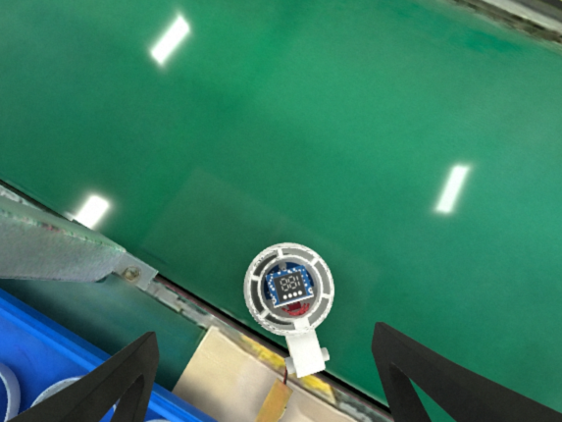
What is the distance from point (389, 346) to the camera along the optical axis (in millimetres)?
97

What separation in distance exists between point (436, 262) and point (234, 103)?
223 mm

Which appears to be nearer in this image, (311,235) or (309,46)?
(311,235)

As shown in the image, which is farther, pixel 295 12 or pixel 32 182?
pixel 295 12

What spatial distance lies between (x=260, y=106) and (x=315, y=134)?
0.189 feet

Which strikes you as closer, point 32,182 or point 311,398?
point 311,398

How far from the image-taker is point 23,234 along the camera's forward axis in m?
0.12

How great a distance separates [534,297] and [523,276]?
0.058 ft

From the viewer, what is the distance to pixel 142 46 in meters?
0.27

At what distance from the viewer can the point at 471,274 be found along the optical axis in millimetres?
233

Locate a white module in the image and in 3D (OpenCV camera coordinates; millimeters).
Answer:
(281, 279), at (-1, 43, 172)

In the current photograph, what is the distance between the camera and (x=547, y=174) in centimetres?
26.6

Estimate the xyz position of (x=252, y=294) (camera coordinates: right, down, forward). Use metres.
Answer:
(-0.021, 0.061, 0.198)

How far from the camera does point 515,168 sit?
0.27m

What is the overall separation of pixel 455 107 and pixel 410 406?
276 mm

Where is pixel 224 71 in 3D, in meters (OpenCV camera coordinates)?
(-0.056, -0.133, 0.268)

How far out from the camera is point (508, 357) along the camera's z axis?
21.7 centimetres

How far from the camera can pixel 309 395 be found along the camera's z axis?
0.19 meters
